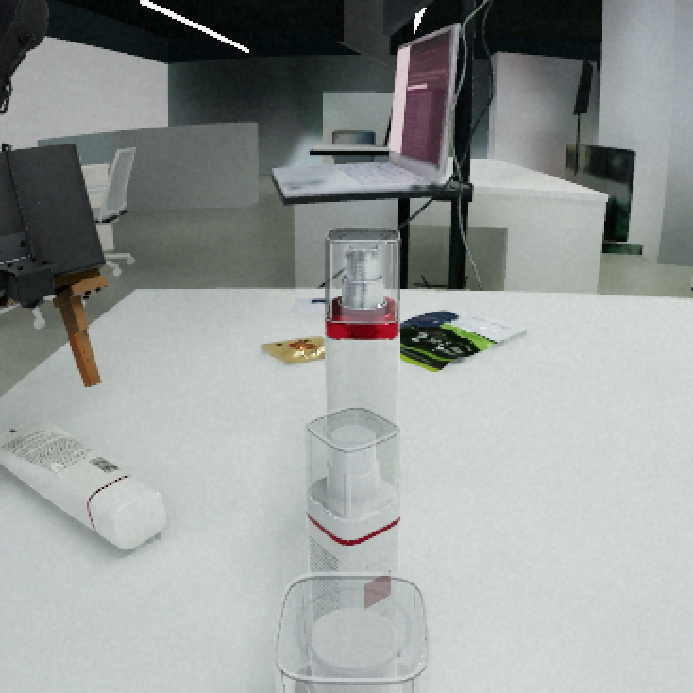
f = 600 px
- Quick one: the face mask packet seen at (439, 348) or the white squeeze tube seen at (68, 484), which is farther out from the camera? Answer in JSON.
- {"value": "face mask packet"}
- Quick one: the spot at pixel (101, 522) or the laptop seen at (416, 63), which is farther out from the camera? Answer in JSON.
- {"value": "laptop seen at (416, 63)"}
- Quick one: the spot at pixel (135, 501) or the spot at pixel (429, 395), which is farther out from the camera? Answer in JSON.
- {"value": "spot at pixel (429, 395)"}
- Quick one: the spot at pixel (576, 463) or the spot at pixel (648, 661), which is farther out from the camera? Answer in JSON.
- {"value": "spot at pixel (576, 463)"}
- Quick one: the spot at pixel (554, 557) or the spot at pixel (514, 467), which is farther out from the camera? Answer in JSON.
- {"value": "spot at pixel (514, 467)"}
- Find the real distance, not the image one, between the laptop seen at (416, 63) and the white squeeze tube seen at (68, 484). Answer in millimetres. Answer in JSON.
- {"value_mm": 915}
